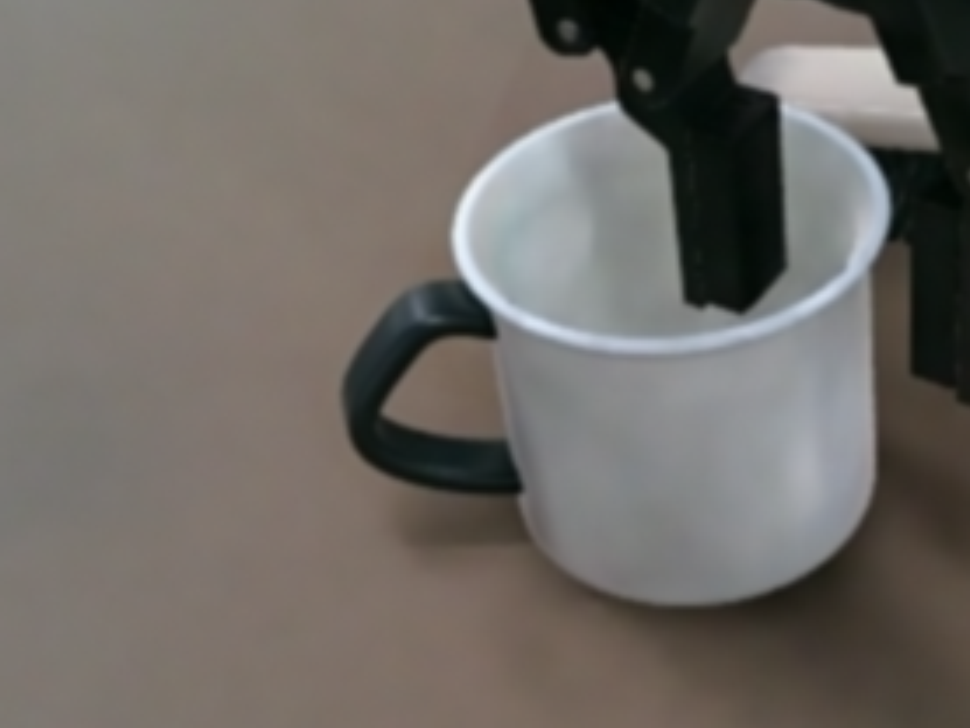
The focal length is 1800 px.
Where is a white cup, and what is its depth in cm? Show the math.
Position in the image: (614, 477)
Opposite edges: (368, 335), (871, 363)
Apparent size = √((871 − 368)² + (363 − 335)²) = 504 px
Physical size ≈ 11.1 cm
Depth = focal length × physical size ÷ apparent size = 1800 × 11.1 ÷ 504 = 39.6 cm
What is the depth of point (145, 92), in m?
0.614
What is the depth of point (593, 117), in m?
0.425
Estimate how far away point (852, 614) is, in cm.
41.1
